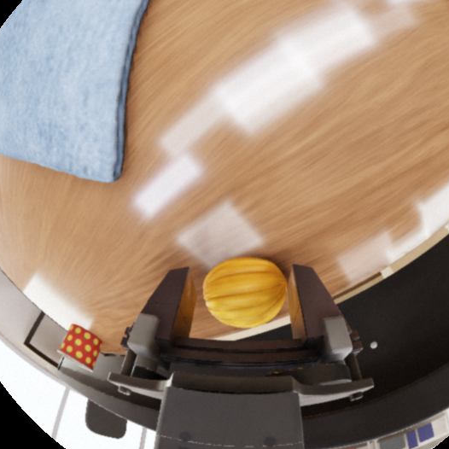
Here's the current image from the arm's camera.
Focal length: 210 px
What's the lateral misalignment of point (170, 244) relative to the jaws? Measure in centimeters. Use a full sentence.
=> Measured left/right from the fingertips, point (170, 244) sits 4.1 cm left.
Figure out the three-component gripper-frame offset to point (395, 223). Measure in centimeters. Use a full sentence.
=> Relative to the gripper's fingertips, point (395, 223) is positioned 9.3 cm right, 2.5 cm up and 1.2 cm forward.
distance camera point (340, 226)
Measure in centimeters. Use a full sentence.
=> From where the picture was taken, point (340, 226) is about 10.7 cm away.
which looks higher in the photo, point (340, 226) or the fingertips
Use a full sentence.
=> Point (340, 226) is higher in the photo.
